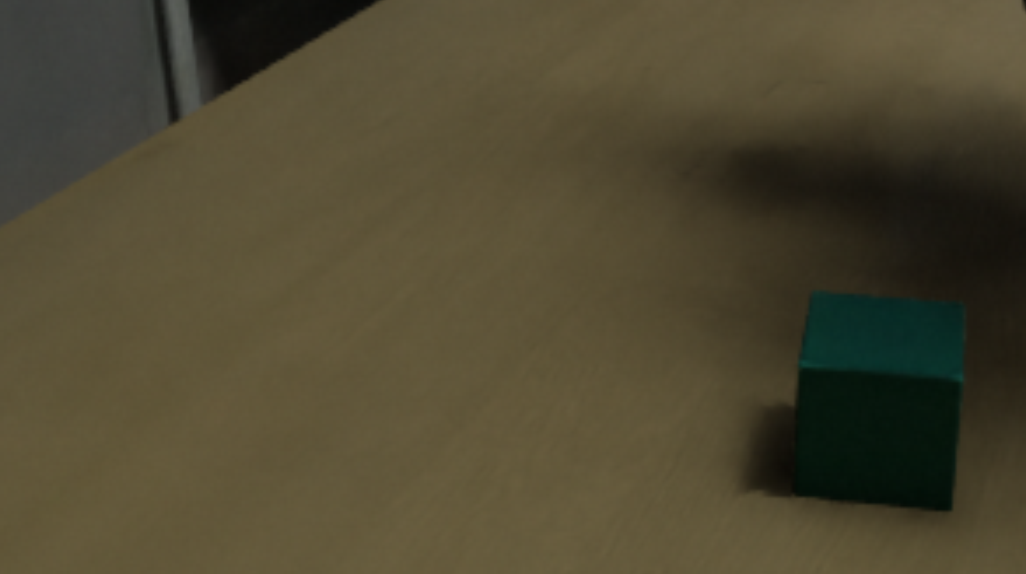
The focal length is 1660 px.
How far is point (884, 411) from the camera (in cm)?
51.2
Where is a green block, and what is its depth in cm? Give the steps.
Location: (898, 372)
Endpoints: (870, 503), (886, 297)
Span in the image = sqrt((886 - 870)^2 + (503 - 297)^2) = 207 px
Physical span: about 6.7 cm
Distance = focal length * physical span / span in the image = 1660 * 6.7 / 207 = 53.7 cm
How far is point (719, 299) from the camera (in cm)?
65.3
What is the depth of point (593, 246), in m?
0.69
